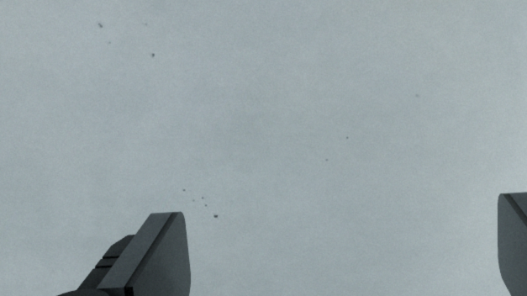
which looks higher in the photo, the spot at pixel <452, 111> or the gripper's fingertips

the spot at pixel <452, 111>

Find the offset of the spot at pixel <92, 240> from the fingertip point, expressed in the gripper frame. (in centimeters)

left: 12.4 cm, down: 7.2 cm and forward: 14.9 cm

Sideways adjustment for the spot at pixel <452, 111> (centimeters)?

right: 5.4 cm

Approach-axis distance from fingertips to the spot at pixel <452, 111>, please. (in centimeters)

13.9 cm

